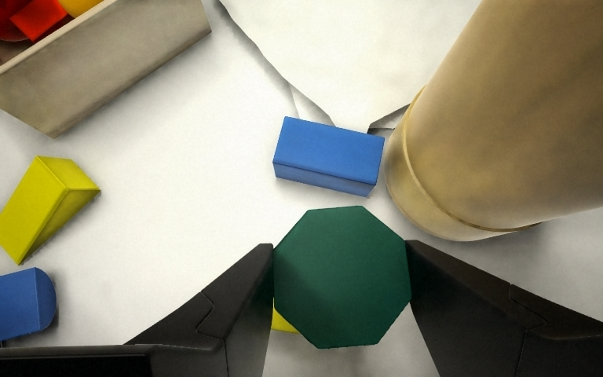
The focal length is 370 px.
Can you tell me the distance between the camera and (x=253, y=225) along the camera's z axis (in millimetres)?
231

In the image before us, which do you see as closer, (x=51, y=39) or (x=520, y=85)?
(x=520, y=85)

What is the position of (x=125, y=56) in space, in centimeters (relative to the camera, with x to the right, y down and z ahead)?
(-10.9, -8.2, 22.9)

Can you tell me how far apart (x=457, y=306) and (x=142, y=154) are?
0.719 feet

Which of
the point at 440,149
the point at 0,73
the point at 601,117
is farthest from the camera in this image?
the point at 0,73

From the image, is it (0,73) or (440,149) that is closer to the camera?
(440,149)

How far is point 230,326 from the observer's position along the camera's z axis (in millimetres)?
61

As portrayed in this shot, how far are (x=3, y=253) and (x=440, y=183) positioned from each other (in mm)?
256

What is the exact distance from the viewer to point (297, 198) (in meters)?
0.236

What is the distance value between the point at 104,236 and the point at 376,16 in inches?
8.51

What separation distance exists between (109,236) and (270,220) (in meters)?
0.100

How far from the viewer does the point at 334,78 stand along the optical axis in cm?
22.7

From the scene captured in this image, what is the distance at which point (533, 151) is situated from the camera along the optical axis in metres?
0.111

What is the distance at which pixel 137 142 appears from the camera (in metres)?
0.244

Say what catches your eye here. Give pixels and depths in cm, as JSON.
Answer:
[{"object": "green octagonal block", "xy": [339, 292], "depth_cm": 10.1}, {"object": "yellow triangle block", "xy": [27, 215], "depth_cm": 21.9}, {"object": "blue block", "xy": [344, 151], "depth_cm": 21.1}]

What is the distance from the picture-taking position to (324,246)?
0.342ft

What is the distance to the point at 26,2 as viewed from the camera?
23.0 centimetres

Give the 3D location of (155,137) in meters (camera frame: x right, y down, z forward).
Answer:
(-0.097, -0.034, 0.245)
